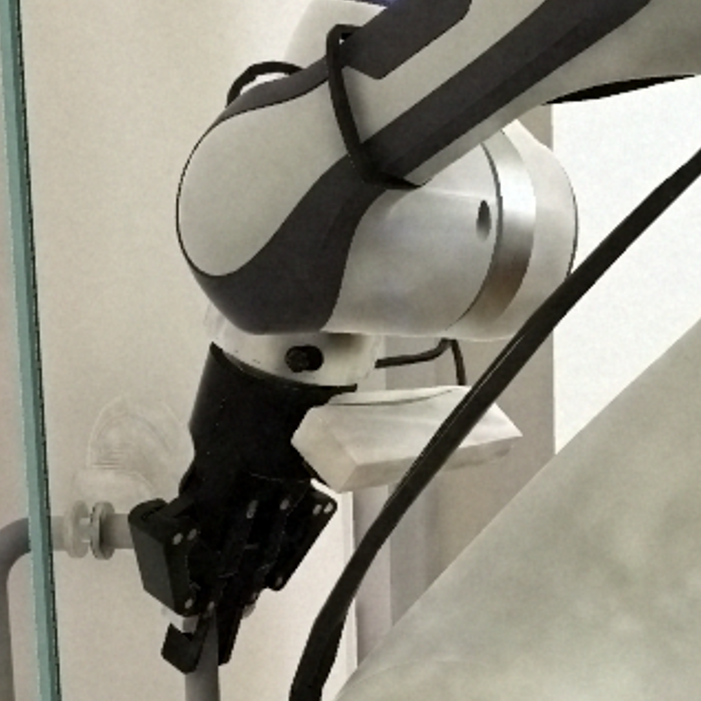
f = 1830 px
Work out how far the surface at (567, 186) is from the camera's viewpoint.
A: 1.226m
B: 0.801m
B
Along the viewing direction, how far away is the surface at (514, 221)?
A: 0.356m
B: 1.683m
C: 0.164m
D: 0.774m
D
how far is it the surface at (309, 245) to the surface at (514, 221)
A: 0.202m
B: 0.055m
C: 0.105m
C
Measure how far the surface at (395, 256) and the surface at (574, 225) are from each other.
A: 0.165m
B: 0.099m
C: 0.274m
B
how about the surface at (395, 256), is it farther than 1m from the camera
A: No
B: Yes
A
